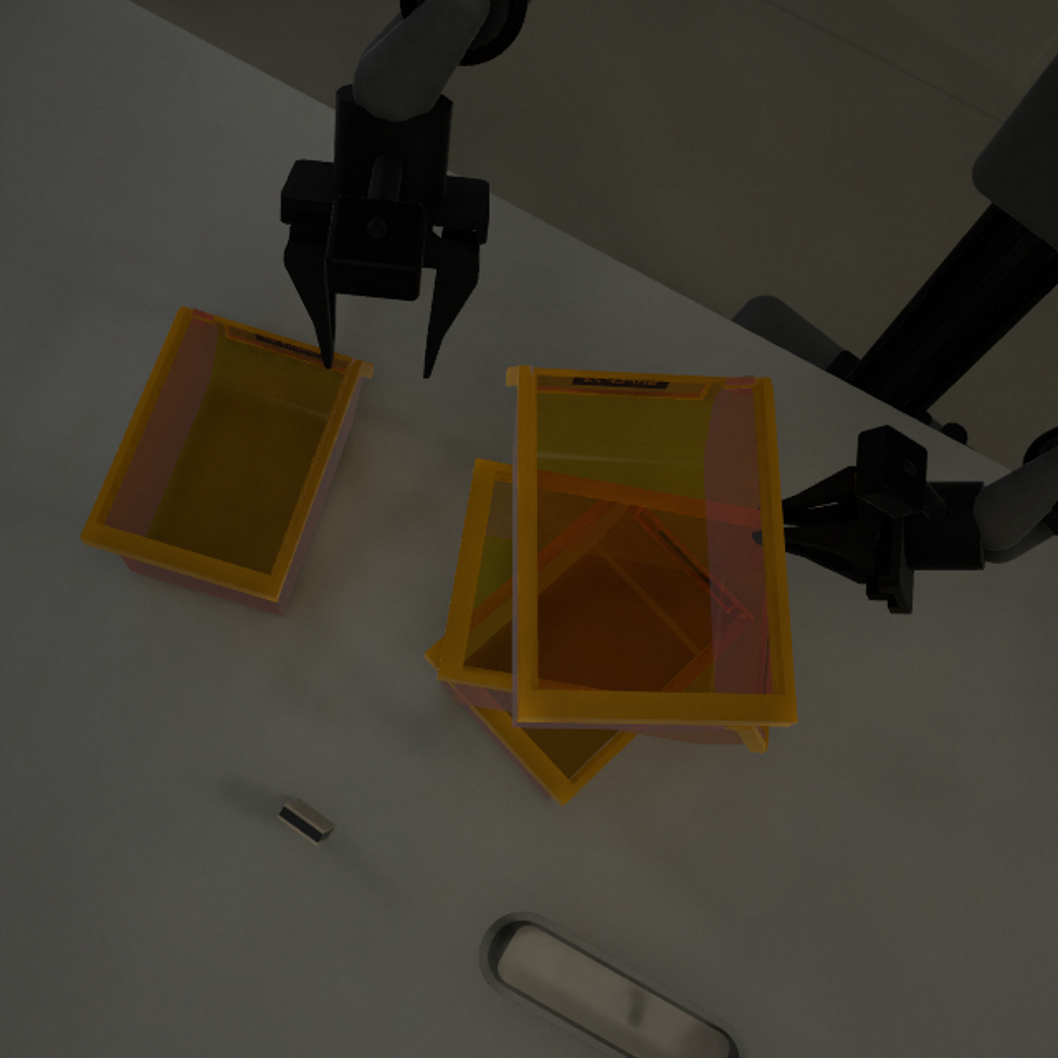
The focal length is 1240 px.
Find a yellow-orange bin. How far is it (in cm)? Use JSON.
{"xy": [643, 536], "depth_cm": 81.1}
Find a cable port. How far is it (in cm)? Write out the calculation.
Location: (564, 976)
Endpoints: (588, 1044), (632, 967)
Size in the image = sqrt((632 - 588)^2 + (1044 - 967)^2) = 89 px
True size: about 6.6 cm
Depth = focal length * true size / size in the image = 1240 * 6.6 / 89 = 92.0 cm
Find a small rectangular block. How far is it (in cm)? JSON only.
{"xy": [323, 829], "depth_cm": 91.9}
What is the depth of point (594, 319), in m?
1.15
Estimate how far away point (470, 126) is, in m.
2.10
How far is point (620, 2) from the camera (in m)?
2.22
